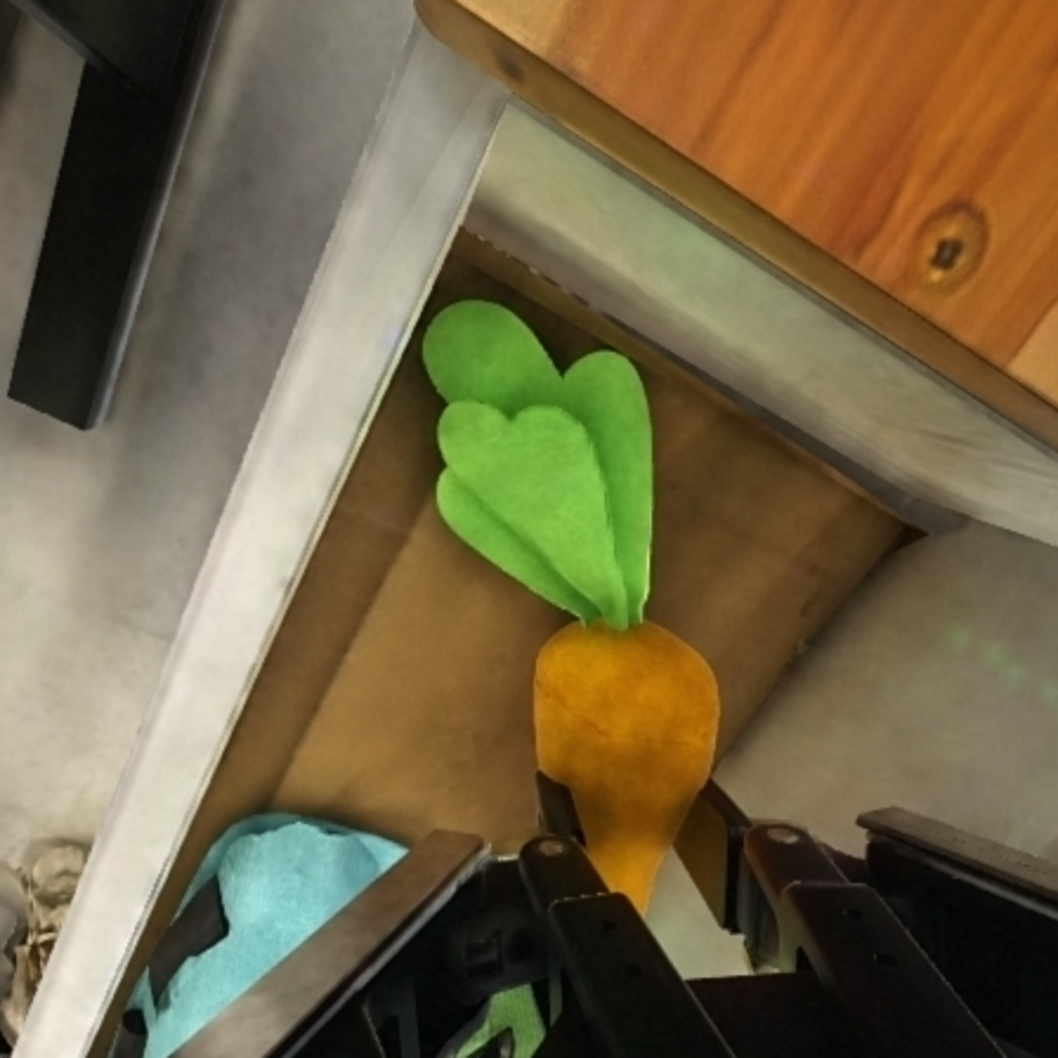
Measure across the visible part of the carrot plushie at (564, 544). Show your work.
Actual span ≈ 13.8 cm
Edge pixels: (507, 309), (650, 892)
Apparent span = √((650 − 507)² + (892 − 309)²) = 600 px
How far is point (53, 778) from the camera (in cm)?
75.5
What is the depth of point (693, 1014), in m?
0.07
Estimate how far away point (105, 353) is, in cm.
55.5
